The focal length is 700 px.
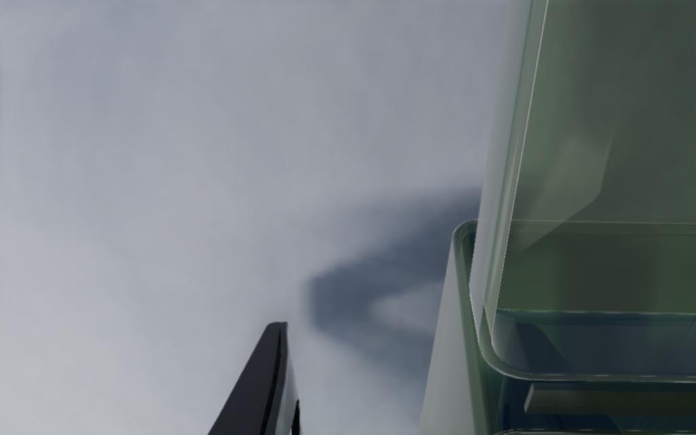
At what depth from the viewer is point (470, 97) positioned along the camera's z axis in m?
0.10

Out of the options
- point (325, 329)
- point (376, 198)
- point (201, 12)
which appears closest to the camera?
point (201, 12)

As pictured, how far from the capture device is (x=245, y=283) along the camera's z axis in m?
0.12

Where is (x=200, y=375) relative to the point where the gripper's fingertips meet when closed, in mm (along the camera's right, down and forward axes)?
(-37, 9, 25)

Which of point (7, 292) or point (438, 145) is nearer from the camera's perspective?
point (438, 145)

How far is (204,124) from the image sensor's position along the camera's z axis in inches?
3.90

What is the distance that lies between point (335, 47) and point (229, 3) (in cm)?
1.4

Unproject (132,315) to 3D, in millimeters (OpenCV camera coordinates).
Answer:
(-39, 18, 127)

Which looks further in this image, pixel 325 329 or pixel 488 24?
pixel 325 329

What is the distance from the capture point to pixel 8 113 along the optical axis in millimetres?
98

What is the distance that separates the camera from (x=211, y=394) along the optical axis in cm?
14.3

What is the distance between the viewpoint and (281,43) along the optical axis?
0.09 m

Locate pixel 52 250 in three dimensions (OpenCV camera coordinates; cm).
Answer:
(-4.9, 0.5, 11.6)

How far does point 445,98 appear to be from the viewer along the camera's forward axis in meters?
0.10

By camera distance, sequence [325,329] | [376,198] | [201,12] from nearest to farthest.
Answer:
1. [201,12]
2. [376,198]
3. [325,329]

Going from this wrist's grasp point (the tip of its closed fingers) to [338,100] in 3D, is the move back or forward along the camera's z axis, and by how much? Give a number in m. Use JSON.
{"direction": "back", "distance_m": 0.018}

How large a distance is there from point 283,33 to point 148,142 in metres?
0.03

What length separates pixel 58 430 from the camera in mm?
152

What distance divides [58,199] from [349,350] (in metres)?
0.06

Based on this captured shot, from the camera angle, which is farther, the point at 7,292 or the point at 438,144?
the point at 7,292

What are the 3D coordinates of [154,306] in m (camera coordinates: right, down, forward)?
(-0.035, 0.016, 0.125)

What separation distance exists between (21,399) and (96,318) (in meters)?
0.03

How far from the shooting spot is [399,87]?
0.10 metres

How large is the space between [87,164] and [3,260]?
0.03 metres

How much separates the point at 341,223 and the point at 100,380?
6.5cm

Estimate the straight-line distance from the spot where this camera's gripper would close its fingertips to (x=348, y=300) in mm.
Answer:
15
